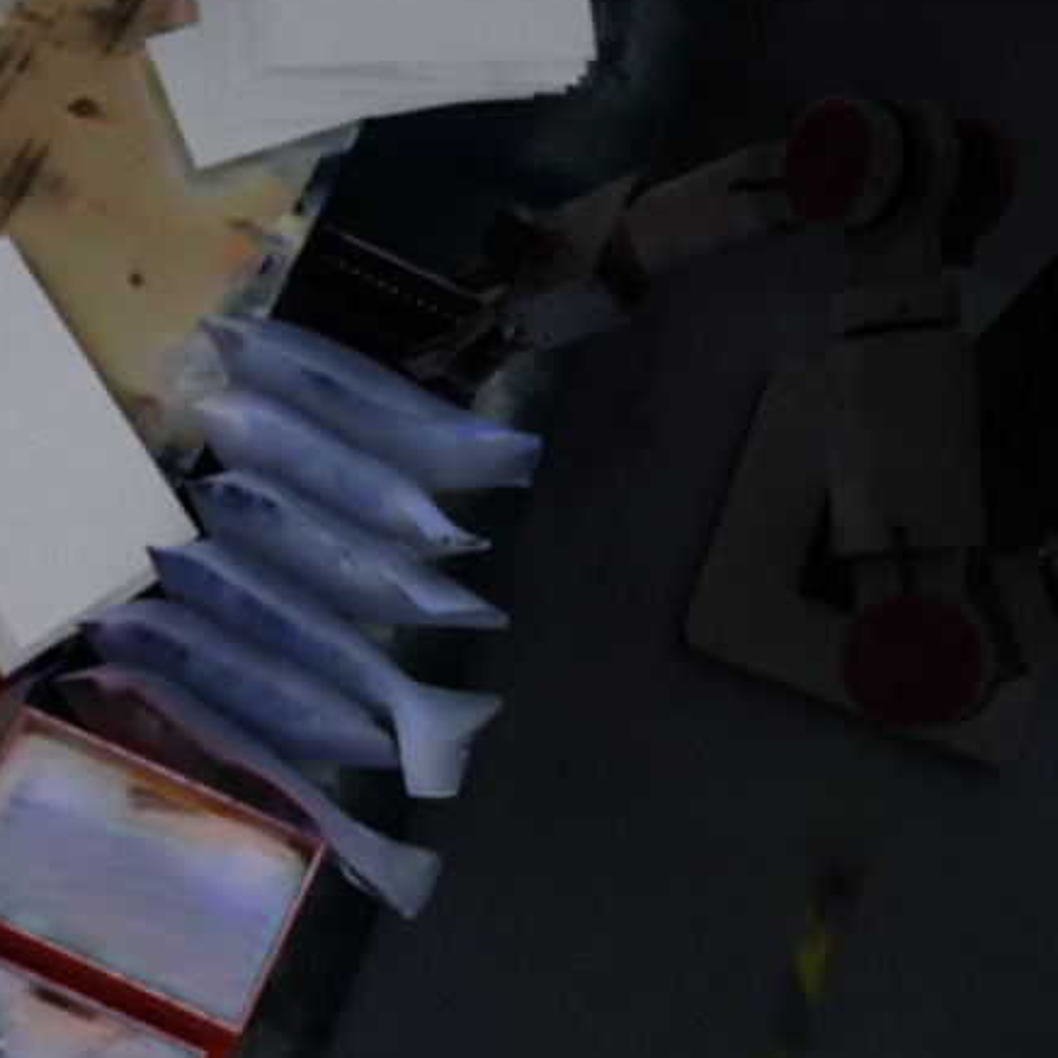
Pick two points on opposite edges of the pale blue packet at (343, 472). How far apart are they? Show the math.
Real size ≈ 18.3 cm
Endpoints: (196, 405), (451, 522)
Size in the image = √((451 − 196)² + (522 − 405)²) = 281 px
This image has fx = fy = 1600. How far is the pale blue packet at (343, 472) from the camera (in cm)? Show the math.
Distance from the camera = focal length × real size / size in the image = 1600 × 18.3 / 281 = 104.2 cm
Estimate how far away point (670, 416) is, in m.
2.015
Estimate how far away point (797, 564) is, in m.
1.932
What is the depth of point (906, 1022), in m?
1.813
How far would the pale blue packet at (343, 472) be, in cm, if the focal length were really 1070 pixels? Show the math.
Distance from the camera = focal length × real size / size in the image = 1070 × 18.3 / 281 = 69.7 cm
